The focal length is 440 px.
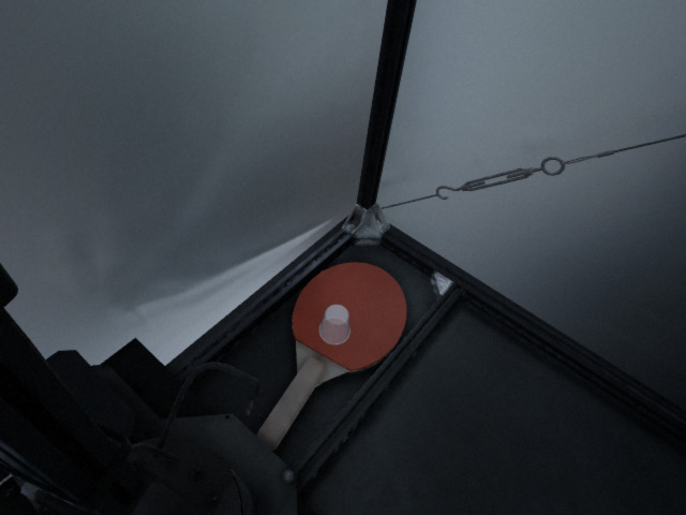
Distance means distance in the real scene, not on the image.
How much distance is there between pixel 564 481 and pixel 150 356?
448 mm

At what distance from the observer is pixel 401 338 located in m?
0.54

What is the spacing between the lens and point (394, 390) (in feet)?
1.64

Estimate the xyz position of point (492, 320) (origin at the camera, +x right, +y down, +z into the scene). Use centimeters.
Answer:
(19.5, 8.2, 57.0)

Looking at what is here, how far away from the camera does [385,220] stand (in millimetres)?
621

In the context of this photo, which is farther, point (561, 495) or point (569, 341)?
point (569, 341)

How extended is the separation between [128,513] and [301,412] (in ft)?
0.90

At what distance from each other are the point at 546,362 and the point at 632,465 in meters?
0.13

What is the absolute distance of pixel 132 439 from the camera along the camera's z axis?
1.190 ft

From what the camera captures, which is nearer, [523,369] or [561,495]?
[561,495]

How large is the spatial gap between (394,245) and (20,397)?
51.3 centimetres

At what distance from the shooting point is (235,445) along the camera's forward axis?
1.324 feet

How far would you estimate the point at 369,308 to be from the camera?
0.54m

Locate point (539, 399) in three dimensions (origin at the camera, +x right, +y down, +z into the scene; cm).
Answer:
(22.8, 16.5, 50.7)

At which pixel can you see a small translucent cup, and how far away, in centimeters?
[339,323], 48.2 centimeters

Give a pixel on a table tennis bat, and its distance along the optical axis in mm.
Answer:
(358, 281), 567 mm

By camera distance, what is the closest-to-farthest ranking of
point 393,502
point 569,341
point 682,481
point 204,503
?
1. point 204,503
2. point 393,502
3. point 682,481
4. point 569,341

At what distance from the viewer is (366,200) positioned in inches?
23.46

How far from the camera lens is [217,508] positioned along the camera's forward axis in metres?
0.31
